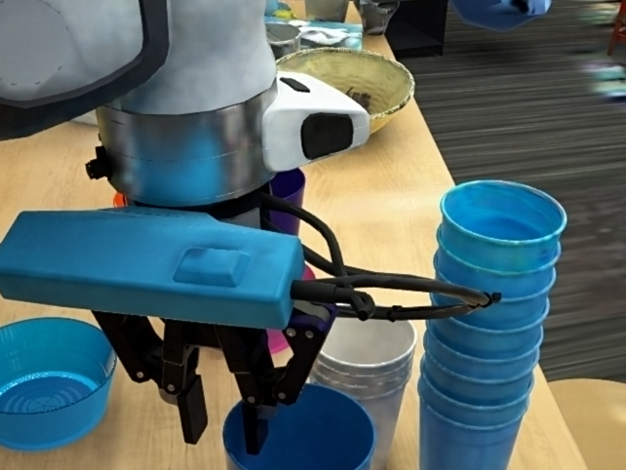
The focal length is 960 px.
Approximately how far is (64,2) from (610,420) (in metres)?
1.09

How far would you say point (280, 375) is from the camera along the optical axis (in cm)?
53.2

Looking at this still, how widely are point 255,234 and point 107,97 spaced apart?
83 millimetres

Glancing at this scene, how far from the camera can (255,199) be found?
471 mm

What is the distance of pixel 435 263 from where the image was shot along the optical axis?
590 mm

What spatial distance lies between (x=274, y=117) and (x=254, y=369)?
0.488ft

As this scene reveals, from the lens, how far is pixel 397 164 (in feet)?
3.91

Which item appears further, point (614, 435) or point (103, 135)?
point (614, 435)

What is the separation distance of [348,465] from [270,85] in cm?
26.2

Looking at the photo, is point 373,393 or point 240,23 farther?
point 373,393

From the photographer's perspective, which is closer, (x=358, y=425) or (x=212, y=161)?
(x=212, y=161)

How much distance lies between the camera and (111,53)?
376 mm

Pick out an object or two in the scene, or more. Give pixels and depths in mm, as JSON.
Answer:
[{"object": "blue bowl", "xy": [27, 389], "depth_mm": 799}, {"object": "light blue cup", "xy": [484, 213], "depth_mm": 611}]

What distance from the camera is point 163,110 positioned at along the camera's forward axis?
16.65 inches

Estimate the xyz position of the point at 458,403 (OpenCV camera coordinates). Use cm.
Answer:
(9.2, 10.6, 60.5)

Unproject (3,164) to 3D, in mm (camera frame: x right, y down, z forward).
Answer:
(-363, -83, 1147)

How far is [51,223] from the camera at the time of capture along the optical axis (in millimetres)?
432

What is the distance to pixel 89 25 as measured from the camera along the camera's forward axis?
366 millimetres
